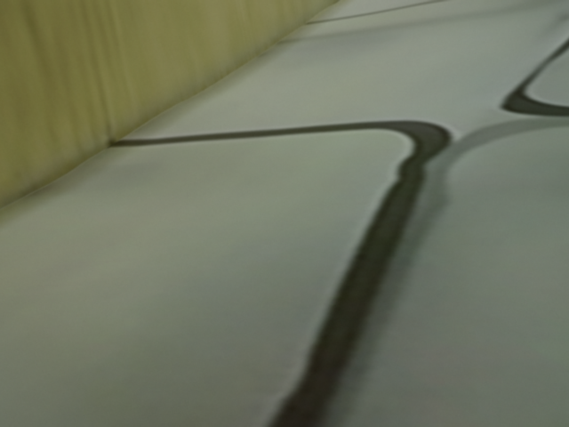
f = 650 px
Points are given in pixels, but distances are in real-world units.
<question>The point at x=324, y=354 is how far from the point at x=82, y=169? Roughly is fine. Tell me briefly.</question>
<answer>Close to 16 centimetres.</answer>
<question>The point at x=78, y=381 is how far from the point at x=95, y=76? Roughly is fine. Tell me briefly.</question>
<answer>Close to 16 centimetres.</answer>
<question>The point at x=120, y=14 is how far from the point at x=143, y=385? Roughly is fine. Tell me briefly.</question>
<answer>Close to 19 centimetres.</answer>
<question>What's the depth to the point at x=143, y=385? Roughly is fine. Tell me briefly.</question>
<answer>11 centimetres, roughly.</answer>
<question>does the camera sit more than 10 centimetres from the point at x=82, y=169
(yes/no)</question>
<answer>yes</answer>
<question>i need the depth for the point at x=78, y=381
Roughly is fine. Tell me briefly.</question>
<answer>12 centimetres, roughly.</answer>
